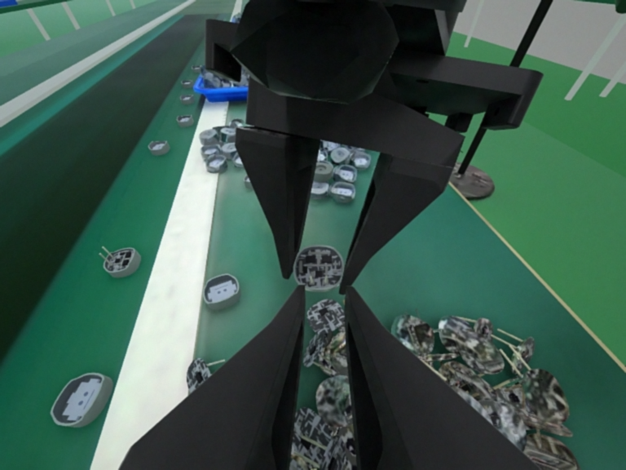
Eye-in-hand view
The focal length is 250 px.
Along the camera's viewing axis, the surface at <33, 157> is 38.5cm out.
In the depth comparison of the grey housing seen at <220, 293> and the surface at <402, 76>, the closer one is the surface at <402, 76>.
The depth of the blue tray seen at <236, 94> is 50.0cm.
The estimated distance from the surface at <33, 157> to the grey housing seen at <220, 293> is 43.8cm.
